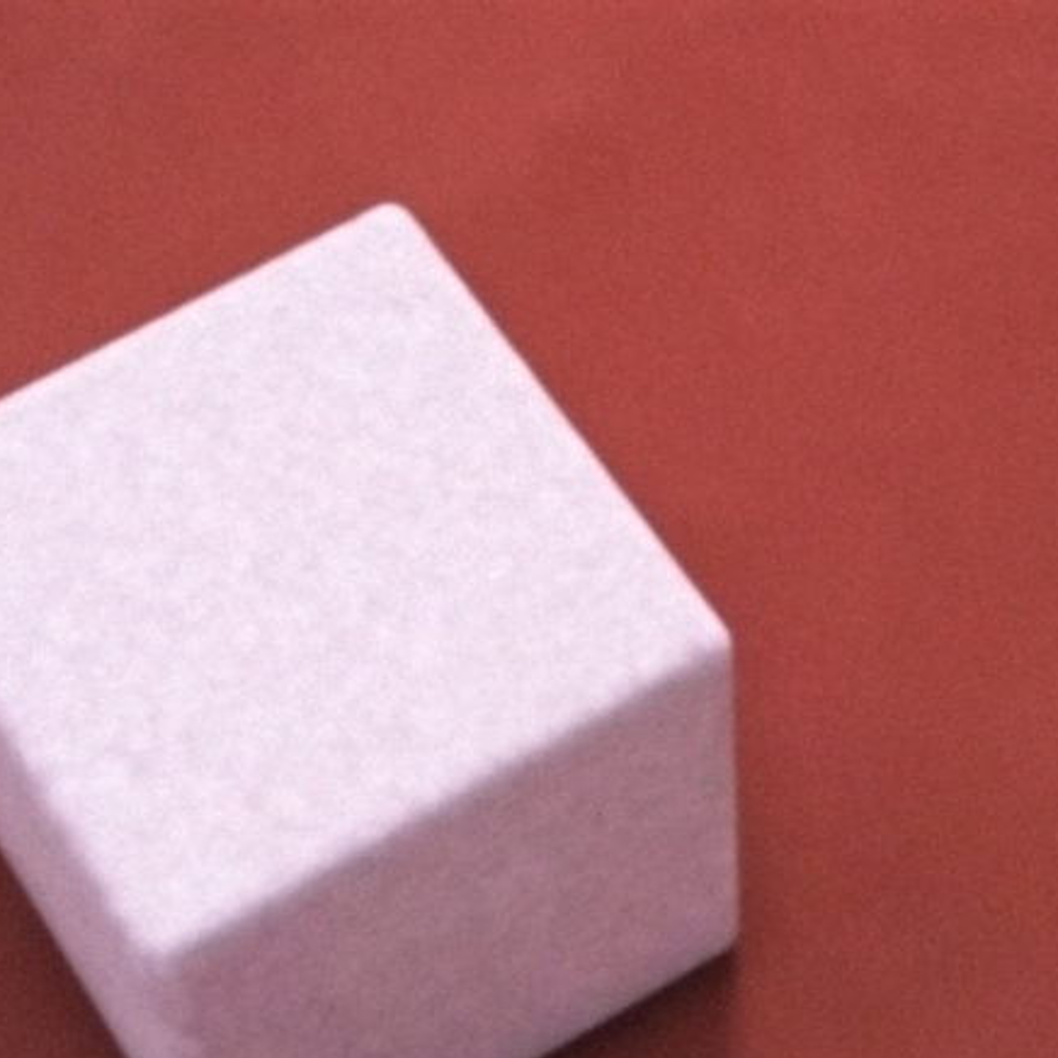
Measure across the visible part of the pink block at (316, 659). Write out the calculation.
Physical size ≈ 8.0 cm
Edge pixels: (128, 337), (545, 1052)
Apparent size = √((545 - 128)² + (1052 - 337)²) = 828 px
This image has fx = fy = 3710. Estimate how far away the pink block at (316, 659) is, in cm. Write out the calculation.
Distance from the camera = focal length × physical size / apparent size = 3710 × 8.0 / 828 = 35.8 cm
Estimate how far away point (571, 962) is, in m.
0.349
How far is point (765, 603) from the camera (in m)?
0.389
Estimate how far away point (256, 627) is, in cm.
32.3
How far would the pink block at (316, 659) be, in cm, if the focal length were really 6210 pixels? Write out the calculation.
Distance from the camera = focal length × physical size / apparent size = 6210 × 8.0 / 828 = 60.0 cm
